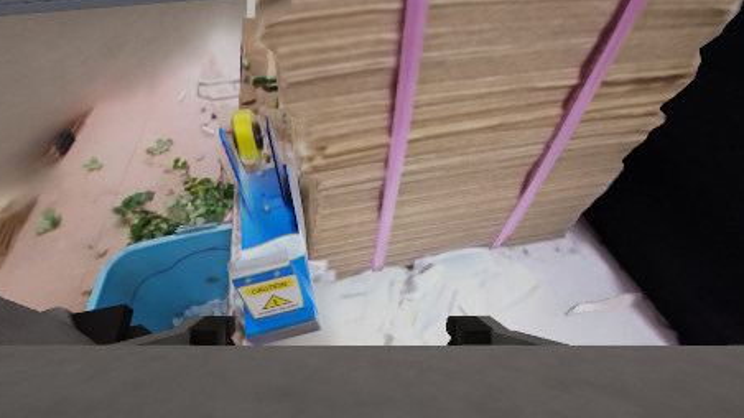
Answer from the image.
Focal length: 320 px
What's the left-right, up-down, front-back correction to get the jaws on the blue tape dispenser near [275, 257] (mm)? -> left: 43 millimetres, then up: 15 millimetres, then forward: 89 millimetres
How far does the arm still need to advance before the fingertips are even with point [741, 152] (mm)? -> approximately 107 millimetres
to reach point [741, 152] do the jaws go right? Answer yes or no. -> yes
displacement to point [320, 127], fingertip origin, gripper axes
Report lengths in mm. -> left: 13 millimetres, then up: 95 millimetres, then forward: 68 millimetres
